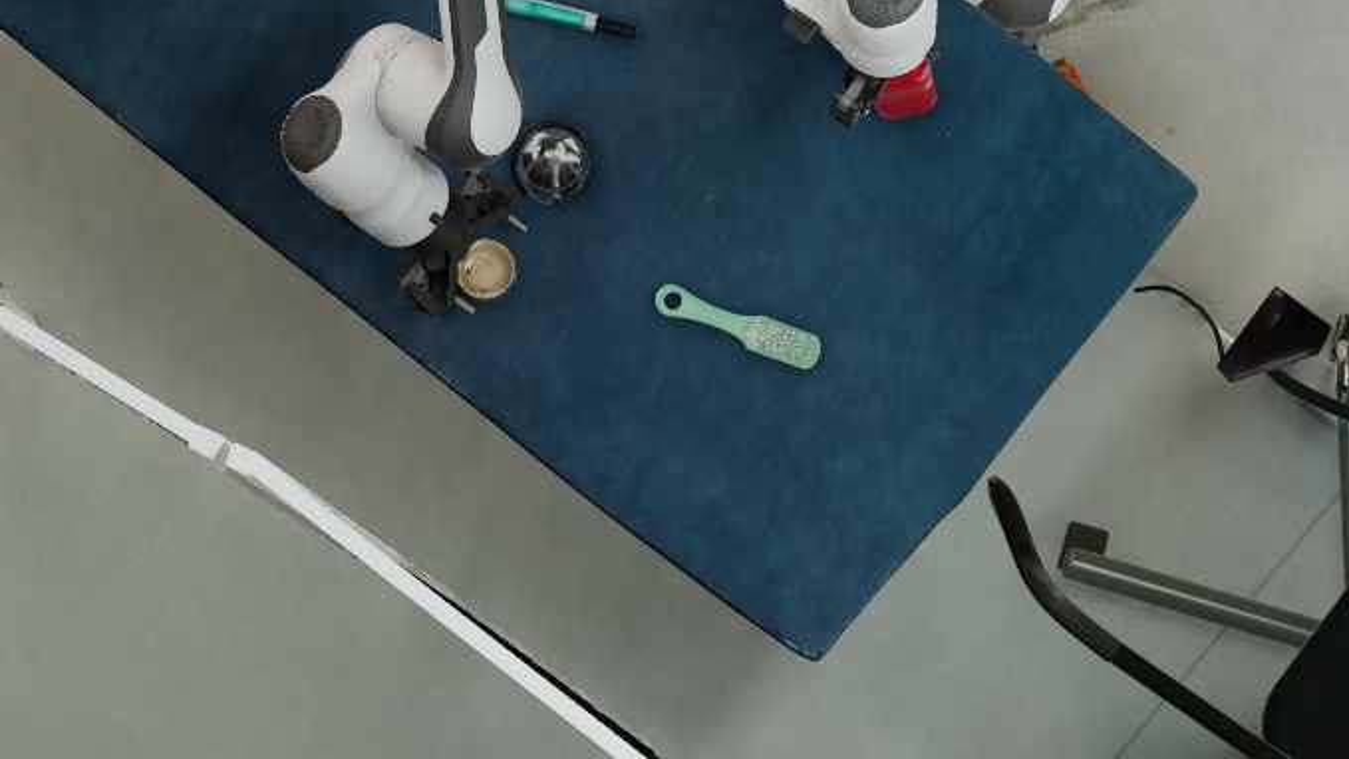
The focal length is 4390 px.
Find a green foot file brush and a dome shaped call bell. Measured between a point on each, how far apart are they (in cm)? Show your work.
Green foot file brush: at (759, 340), depth ≈ 424.6 cm
Dome shaped call bell: at (569, 161), depth ≈ 424.9 cm
Offset in the image plane ≈ 25.3 cm
Depth offset = 424.9 - 424.6 = 0.3 cm
Straight-line distance = sqrt(offset in the image plane^2 + depth offset^2) = sqrt(25.3^2 + 0.3^2) = 25.3 cm
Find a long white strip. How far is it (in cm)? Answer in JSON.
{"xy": [277, 487], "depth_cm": 322.6}
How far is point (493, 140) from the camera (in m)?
3.956
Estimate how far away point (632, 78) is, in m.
4.295
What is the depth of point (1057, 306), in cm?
425.5
